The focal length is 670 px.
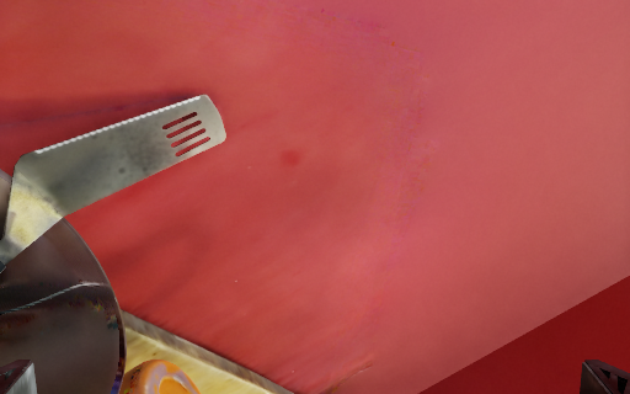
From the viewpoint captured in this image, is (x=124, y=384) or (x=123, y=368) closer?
(x=123, y=368)

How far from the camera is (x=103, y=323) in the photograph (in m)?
0.416

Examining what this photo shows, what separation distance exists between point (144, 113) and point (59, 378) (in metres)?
0.169

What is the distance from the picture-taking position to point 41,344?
1.385 ft

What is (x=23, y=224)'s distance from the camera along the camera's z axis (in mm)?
399

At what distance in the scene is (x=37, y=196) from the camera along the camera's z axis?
40.3 cm

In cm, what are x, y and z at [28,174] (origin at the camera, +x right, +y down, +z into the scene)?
(-17.0, -1.4, 39.7)

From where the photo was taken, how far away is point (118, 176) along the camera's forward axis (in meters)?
0.424

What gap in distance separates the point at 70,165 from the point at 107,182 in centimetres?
2.6

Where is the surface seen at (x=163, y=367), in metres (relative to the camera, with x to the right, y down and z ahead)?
(-0.115, 0.129, 0.505)

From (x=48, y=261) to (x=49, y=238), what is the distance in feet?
0.052

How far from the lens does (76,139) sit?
402 mm

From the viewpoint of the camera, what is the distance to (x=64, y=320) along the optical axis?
42.3 cm

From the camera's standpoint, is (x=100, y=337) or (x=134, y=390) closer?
(x=100, y=337)

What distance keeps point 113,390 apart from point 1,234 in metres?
0.124

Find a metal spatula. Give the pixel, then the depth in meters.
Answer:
(81, 171), 0.411 meters

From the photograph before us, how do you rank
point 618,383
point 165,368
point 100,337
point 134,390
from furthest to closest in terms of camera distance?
point 165,368, point 134,390, point 100,337, point 618,383

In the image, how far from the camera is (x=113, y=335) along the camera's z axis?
1.340 feet
